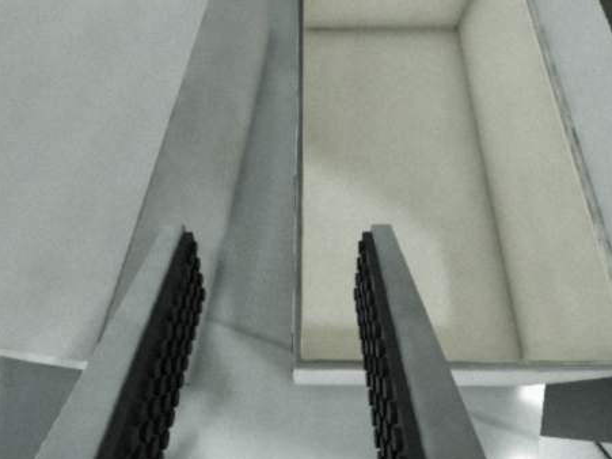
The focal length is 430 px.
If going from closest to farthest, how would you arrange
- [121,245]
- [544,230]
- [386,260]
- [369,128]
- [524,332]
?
[386,260], [121,245], [544,230], [524,332], [369,128]

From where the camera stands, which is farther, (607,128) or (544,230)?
(544,230)

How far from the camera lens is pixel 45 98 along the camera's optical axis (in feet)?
0.47

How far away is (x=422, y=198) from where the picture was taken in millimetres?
265

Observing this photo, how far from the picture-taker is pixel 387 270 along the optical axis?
8.4 centimetres

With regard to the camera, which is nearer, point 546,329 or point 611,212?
point 611,212

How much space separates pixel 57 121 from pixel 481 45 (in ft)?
0.84

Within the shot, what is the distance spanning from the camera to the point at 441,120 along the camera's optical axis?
0.945 feet

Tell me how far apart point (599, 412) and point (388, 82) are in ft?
1.21

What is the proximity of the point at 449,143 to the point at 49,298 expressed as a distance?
0.24 m

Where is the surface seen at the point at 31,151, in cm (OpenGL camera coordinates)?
(-8.8, 2.5, -13.6)

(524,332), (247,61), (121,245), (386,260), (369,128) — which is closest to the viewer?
(386,260)

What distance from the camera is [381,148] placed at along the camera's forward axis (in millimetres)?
279

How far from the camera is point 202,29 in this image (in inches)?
6.39

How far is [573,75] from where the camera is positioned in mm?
191

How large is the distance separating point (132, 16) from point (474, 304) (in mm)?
216

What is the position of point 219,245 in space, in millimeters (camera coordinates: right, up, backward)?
(-50, -9, -246)

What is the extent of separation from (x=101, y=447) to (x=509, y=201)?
23.8 cm

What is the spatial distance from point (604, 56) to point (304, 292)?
177 mm

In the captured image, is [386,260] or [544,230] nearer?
[386,260]

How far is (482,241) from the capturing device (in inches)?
10.02

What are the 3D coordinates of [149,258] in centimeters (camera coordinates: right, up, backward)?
(-3.2, -0.6, -8.7)

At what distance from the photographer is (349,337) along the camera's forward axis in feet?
0.76
